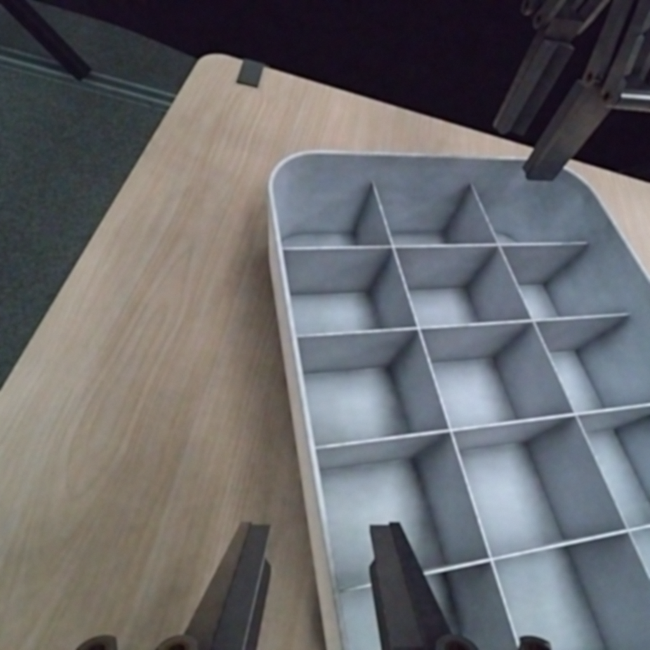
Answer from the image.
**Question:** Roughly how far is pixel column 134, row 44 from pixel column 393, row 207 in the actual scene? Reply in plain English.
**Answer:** They're about 144.1 centimeters apart.

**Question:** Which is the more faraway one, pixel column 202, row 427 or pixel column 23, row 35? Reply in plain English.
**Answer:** Pixel column 23, row 35 is deeper.

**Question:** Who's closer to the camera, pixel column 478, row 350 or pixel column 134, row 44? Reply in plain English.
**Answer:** Pixel column 478, row 350, I think.

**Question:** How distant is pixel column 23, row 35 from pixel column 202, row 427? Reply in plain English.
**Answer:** It's about 158.6 centimeters.

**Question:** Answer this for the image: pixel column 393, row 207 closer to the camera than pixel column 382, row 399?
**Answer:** no

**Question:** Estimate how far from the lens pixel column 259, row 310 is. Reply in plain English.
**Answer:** Somewhere near 32.2 centimeters.

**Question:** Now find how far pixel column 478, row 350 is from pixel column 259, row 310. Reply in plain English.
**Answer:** That's roughly 15.3 centimeters.

